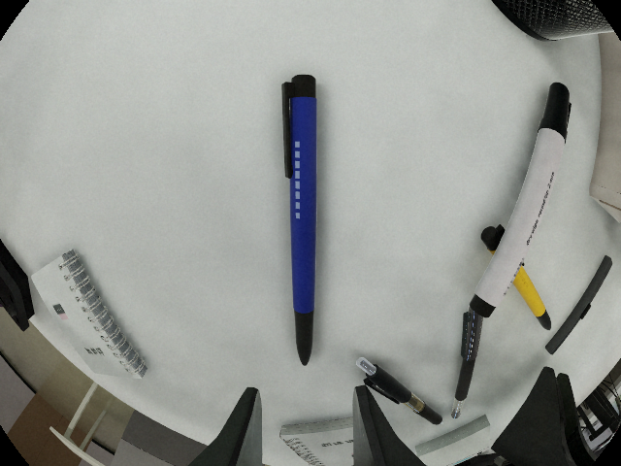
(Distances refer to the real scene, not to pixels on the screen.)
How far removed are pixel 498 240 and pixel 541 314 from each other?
0.291 feet

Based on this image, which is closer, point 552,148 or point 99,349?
point 552,148

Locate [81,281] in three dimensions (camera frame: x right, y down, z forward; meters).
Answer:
(-0.147, 0.031, 0.112)

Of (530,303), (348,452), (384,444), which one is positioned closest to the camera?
(384,444)

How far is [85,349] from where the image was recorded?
13.4 cm

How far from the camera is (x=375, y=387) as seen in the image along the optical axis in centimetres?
13.5

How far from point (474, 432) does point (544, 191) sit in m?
0.262

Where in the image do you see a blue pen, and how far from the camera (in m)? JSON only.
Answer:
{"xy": [302, 107], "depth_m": 0.081}

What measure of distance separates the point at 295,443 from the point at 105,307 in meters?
0.184

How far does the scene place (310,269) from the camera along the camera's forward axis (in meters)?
0.103

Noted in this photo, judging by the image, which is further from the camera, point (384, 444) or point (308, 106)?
point (308, 106)

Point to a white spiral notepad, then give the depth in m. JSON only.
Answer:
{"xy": [112, 349], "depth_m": 0.126}

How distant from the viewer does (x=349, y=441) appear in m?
0.161

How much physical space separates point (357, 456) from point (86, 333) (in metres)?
0.196

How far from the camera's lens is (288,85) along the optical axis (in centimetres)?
7.8

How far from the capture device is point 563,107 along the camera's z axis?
2.62 inches

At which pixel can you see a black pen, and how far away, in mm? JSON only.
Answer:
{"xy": [393, 391], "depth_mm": 133}

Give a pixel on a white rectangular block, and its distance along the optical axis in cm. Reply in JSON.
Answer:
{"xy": [429, 453], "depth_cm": 18.0}

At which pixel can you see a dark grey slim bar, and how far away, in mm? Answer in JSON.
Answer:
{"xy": [573, 318], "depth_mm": 125}

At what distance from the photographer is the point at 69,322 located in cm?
12.5

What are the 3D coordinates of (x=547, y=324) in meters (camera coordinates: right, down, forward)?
(0.178, 0.069, 0.120)

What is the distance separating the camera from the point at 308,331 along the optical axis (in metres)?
0.116

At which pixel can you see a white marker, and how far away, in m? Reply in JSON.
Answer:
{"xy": [485, 294], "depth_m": 0.092}
